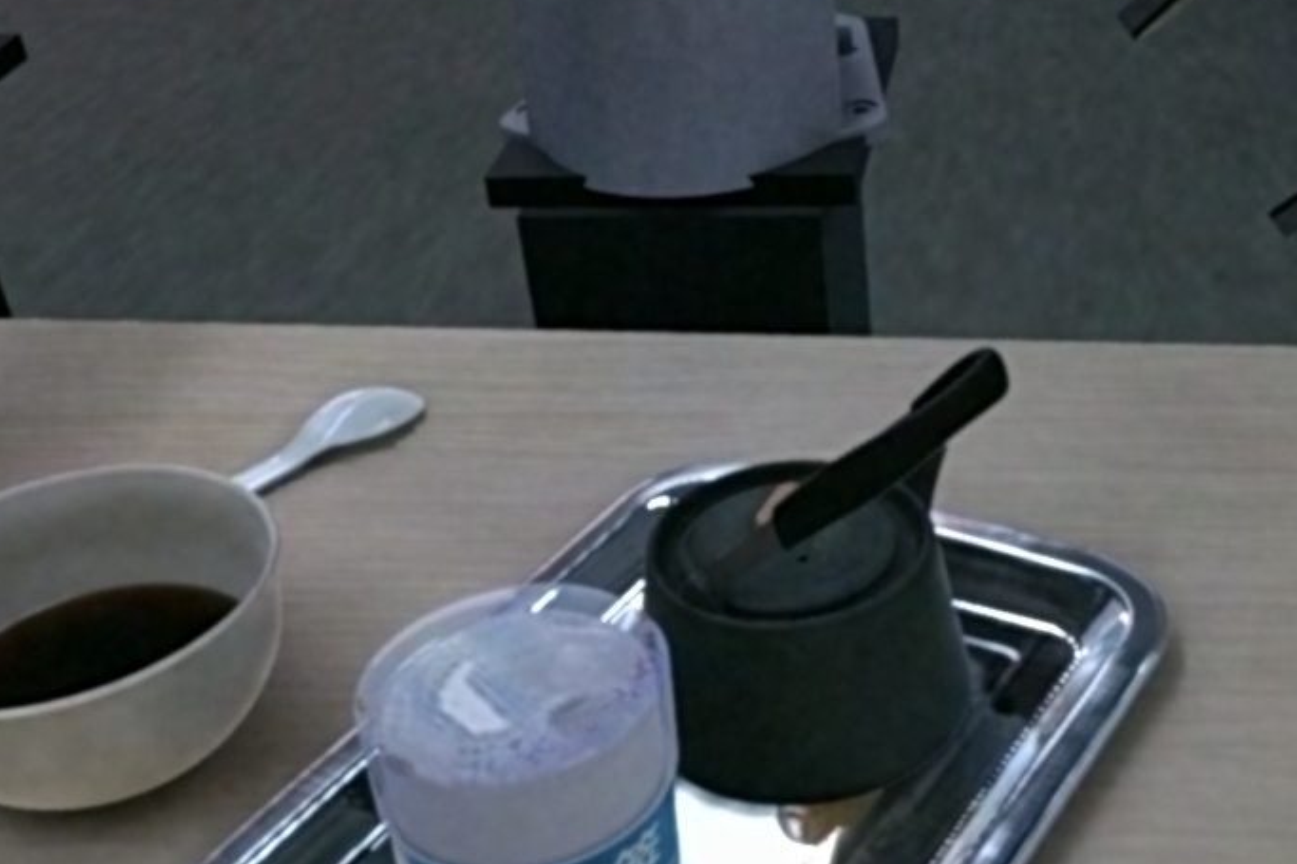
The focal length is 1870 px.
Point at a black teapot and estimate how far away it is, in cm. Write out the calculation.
Pixel: (864, 684)
Endpoints: (645, 547), (949, 585)
Apparent size = √((949 − 645)² + (585 − 547)²) = 306 px
True size ≈ 8.4 cm
Distance from the camera = focal length × true size / apparent size = 1870 × 8.4 / 306 = 51.3 cm
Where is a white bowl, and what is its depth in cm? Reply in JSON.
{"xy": [122, 654], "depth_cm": 55.5}
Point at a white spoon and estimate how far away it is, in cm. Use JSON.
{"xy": [338, 428], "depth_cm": 67.8}
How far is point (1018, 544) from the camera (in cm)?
58.4
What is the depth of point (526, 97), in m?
0.873
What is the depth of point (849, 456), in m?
0.452
